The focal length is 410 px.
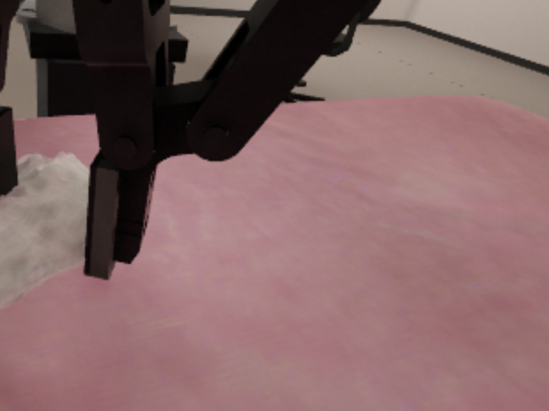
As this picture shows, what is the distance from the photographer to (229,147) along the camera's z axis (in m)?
0.08

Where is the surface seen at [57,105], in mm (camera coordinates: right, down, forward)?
(-230, -106, 385)

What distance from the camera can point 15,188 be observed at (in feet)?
0.33

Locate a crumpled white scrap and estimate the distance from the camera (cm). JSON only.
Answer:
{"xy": [7, 264], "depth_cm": 8.3}

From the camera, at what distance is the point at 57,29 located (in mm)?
363

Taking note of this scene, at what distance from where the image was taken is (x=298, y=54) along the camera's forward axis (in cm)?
7.4

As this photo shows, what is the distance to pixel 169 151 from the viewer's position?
8.8 centimetres

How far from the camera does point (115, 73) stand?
2.83 inches

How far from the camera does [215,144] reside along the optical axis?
0.08m

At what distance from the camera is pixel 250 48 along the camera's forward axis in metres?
0.07
